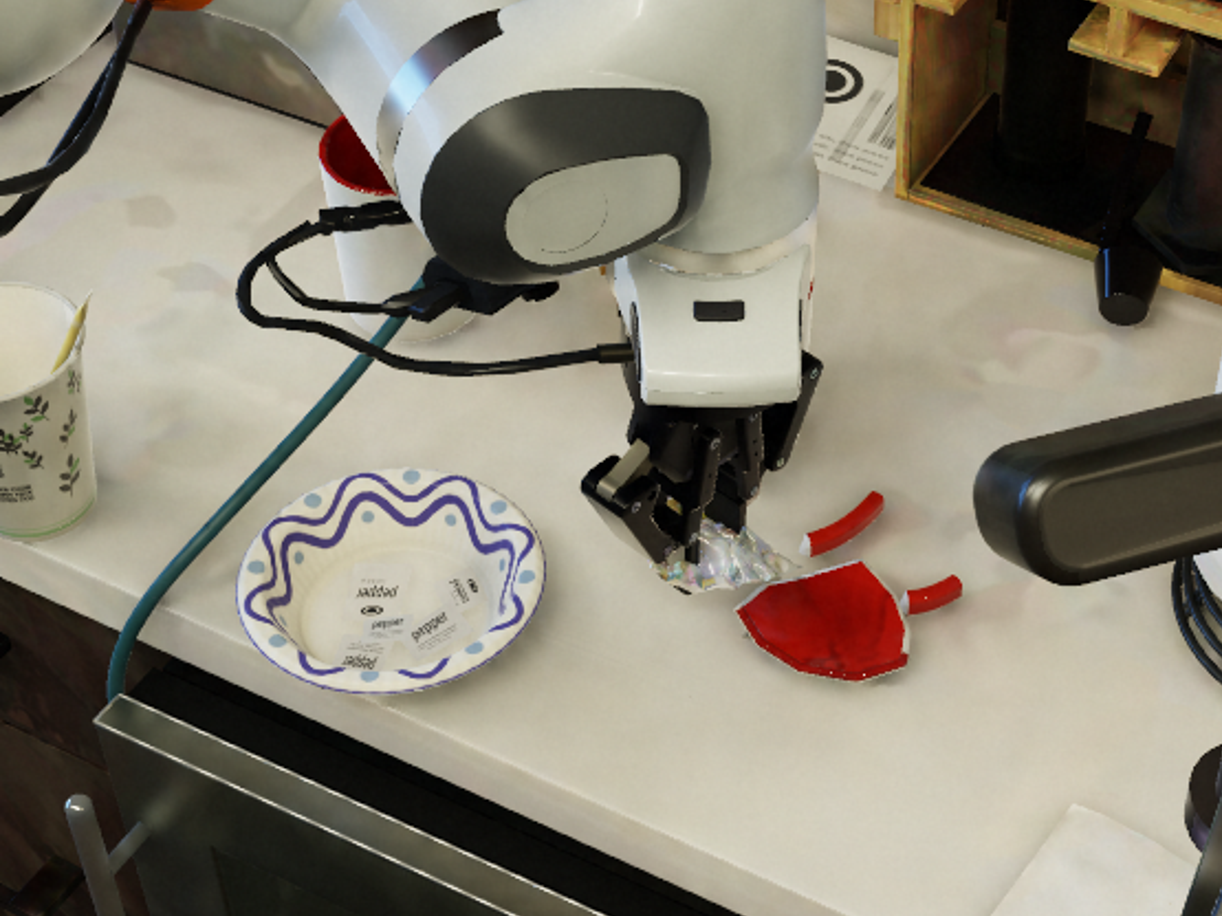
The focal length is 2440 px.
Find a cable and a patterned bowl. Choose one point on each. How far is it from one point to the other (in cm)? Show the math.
Cable: pixel (197, 540), depth ≈ 121.6 cm
Patterned bowl: pixel (437, 507), depth ≈ 124.6 cm
Gap in the image plane ≈ 11.6 cm
Depth gap = 124.6 − 121.6 = 3.0 cm
Straight-line distance = √(gap in the image plane² + depth gap²) = √(11.6² + 3.0²) = 12.0 cm
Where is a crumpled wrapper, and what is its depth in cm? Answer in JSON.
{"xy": [729, 562], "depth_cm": 113.8}
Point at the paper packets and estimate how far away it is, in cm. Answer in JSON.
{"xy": [382, 597], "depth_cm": 122.7}
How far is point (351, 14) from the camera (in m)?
0.932
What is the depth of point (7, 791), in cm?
149.0
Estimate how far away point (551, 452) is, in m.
1.310
